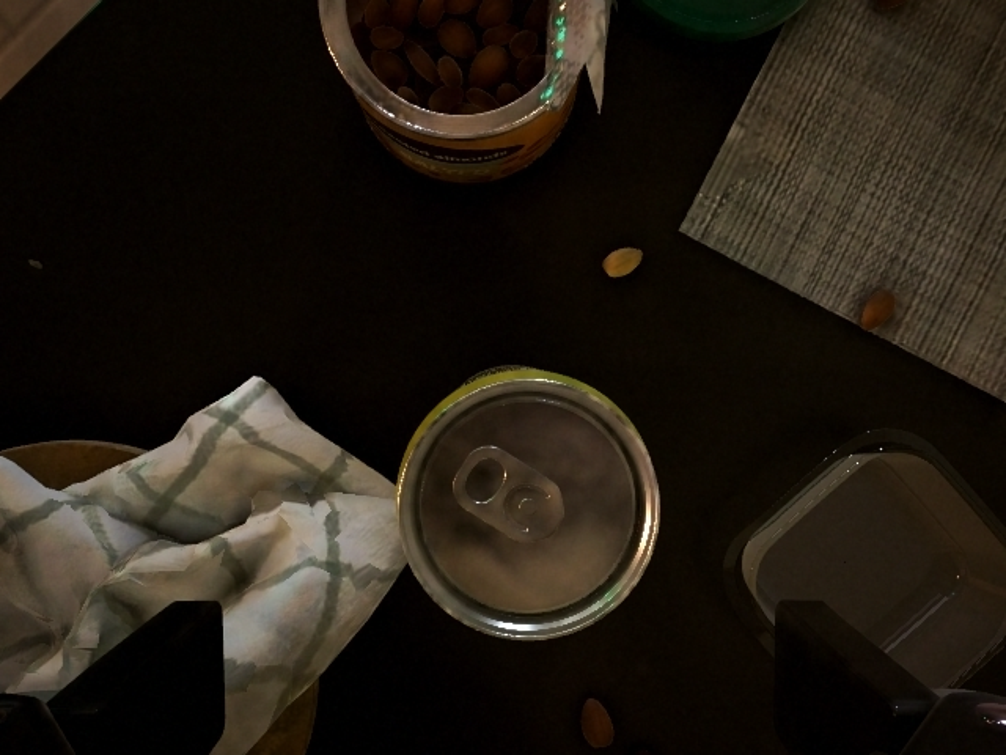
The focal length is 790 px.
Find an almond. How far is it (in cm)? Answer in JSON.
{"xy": [488, 68], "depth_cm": 26.2}
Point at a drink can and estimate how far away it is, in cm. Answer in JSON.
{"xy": [544, 529], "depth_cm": 16.4}
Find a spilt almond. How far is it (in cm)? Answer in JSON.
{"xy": [596, 718], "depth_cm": 30.3}
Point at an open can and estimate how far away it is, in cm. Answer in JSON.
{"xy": [539, 120], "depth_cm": 25.4}
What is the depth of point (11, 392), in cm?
30.5
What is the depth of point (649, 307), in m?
0.307
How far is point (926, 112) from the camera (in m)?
0.305
